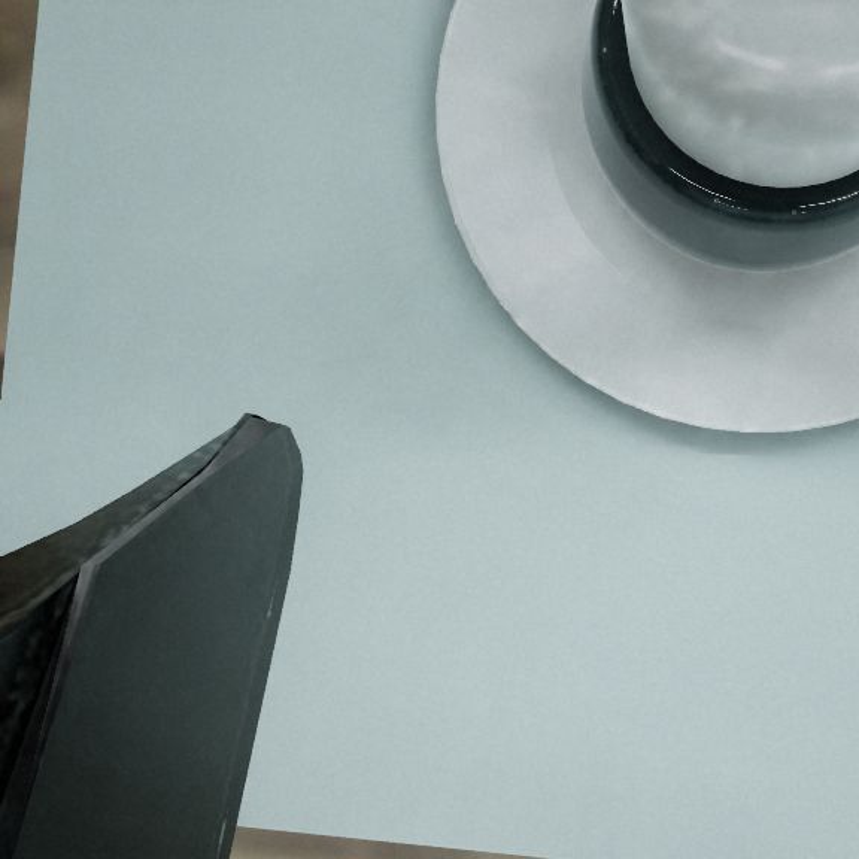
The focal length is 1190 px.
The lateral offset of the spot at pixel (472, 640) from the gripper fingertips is 2.5 cm left.
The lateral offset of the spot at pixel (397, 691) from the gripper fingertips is 4.1 cm left.
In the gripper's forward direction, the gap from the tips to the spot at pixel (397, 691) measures 1.1 cm.
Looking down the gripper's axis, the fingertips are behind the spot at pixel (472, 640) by 2.0 cm.
